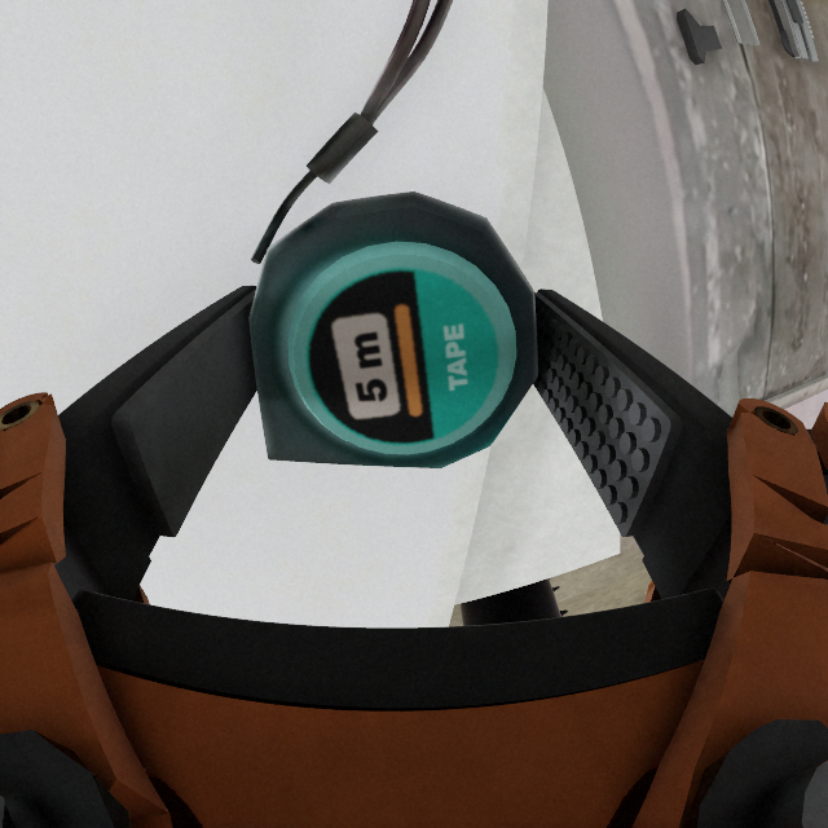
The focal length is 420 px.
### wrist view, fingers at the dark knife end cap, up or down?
Move the hand up.

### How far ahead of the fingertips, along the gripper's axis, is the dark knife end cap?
Still 9.9 cm.

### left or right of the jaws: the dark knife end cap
Pretty sure it's right.

